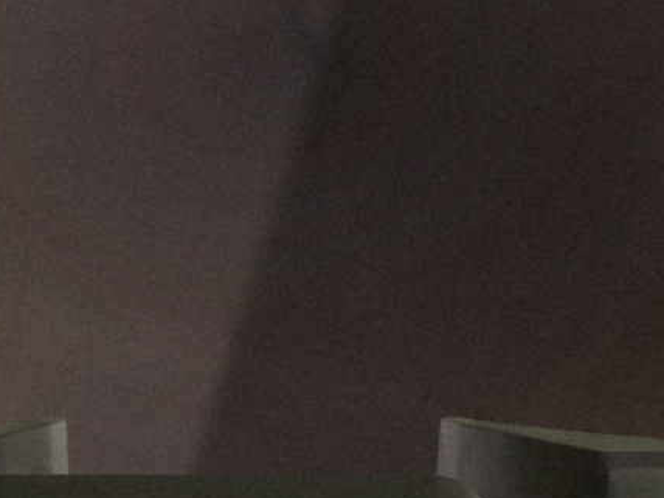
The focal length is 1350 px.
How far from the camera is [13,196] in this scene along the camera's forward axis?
108.7cm

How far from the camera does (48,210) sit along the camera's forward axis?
43.21 inches

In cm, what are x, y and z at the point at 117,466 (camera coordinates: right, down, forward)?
(-20.7, 20.9, 129.0)

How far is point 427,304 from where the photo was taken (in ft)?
3.86

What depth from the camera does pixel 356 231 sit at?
44.24 inches

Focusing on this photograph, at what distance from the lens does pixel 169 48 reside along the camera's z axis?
1.01m

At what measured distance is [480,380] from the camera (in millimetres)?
1235

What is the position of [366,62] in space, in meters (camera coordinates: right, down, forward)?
(0.026, -0.141, 1.024)

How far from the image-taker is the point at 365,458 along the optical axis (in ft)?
4.24

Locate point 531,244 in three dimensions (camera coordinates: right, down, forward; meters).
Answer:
(0.165, -0.004, 1.139)

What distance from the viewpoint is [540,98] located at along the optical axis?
105.0cm

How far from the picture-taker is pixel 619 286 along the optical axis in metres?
1.17
